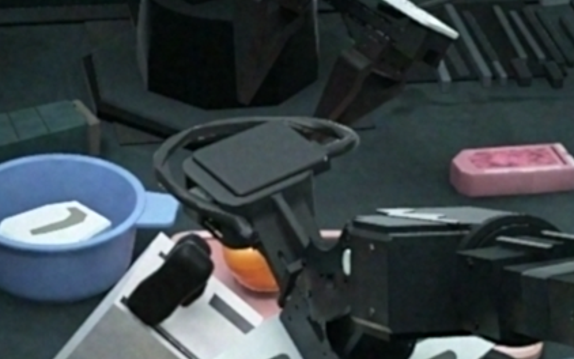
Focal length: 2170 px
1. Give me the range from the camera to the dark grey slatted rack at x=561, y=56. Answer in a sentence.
The dark grey slatted rack at x=561, y=56 is at a depth of 1.64 m.
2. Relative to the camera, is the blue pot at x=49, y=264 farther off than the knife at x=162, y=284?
Yes.
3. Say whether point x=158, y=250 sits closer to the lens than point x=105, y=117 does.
Yes.
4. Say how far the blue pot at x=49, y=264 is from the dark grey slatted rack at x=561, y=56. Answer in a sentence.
The Euclidean distance from the blue pot at x=49, y=264 to the dark grey slatted rack at x=561, y=56 measures 0.51 m.
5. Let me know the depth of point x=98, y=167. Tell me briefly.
Measured from the camera, point x=98, y=167 is 1.39 m away.
